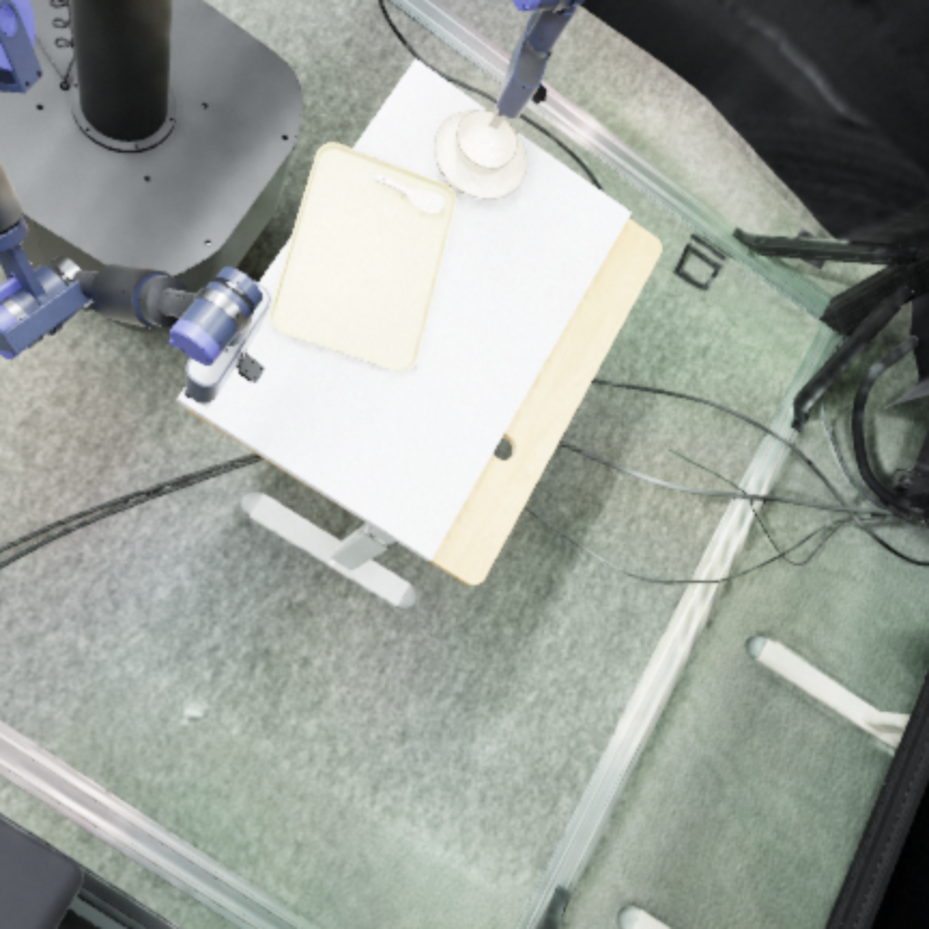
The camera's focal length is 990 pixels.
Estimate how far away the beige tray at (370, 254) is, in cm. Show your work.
Actual size ≈ 26.7 cm
Opposite edges: (292, 235), (438, 278)
Size in pixels = √((438 - 292)² + (278 - 235)²) = 152 px
Depth = focal length · actual size / size in pixels = 990 · 26.7 / 152 = 173.9 cm
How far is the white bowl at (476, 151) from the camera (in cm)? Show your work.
Actual size ≈ 12.2 cm
Opposite edges: (461, 120), (507, 166)
Size in pixels = √((507 - 461)² + (166 - 120)²) = 65 px
Depth = focal length · actual size / size in pixels = 990 · 12.2 / 65 = 185.8 cm
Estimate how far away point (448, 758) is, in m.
2.246
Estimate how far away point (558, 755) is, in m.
2.319
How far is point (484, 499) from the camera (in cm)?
175.4
